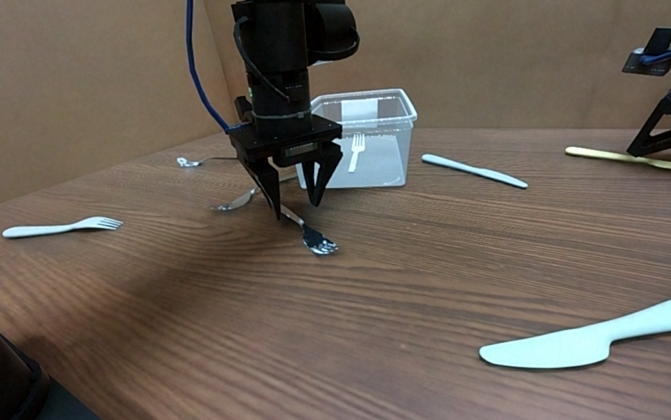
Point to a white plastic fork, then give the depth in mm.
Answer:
[101, 221], 389 mm

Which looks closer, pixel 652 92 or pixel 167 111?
pixel 652 92

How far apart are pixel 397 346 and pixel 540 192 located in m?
0.300

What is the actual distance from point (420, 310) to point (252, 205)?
0.277 m

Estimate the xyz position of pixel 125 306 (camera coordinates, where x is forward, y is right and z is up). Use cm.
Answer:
(25.3, -18.5, -8.5)

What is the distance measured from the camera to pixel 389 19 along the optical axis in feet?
2.112

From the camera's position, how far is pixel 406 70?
2.220 ft

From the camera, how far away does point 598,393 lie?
16.4 centimetres

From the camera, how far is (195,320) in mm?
233

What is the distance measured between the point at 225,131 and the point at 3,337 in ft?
0.812

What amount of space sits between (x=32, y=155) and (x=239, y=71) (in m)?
0.532

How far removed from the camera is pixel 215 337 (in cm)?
21.6

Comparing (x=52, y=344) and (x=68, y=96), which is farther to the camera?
(x=68, y=96)

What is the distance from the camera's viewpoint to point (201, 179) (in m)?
0.535

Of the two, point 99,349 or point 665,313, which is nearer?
point 665,313

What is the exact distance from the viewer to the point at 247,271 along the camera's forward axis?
0.283 m

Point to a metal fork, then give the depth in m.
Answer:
(312,240), 0.318 m

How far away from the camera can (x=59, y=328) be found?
23.7cm

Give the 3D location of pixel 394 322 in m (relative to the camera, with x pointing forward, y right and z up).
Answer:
(0.215, 0.043, -0.082)
